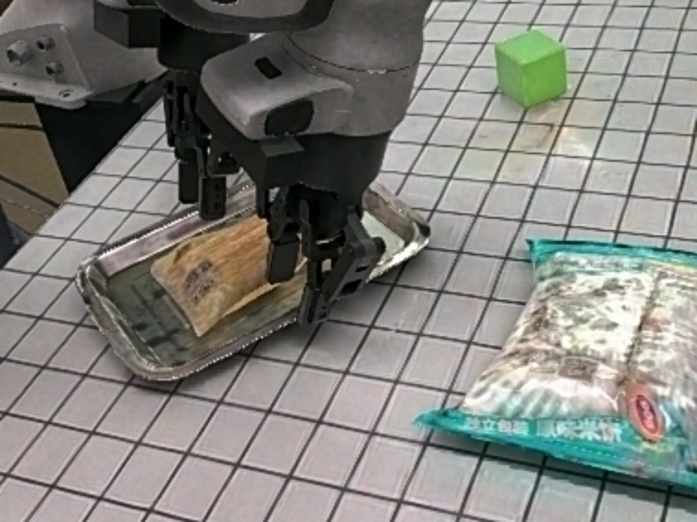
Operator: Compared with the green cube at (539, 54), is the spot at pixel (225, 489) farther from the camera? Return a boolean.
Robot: false
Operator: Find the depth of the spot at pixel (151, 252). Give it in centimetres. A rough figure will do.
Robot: 90 cm
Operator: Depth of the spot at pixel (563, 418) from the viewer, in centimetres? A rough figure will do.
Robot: 66 cm
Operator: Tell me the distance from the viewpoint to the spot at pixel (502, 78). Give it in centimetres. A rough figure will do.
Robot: 100 cm
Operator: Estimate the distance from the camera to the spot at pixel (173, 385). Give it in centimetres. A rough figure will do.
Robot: 78 cm
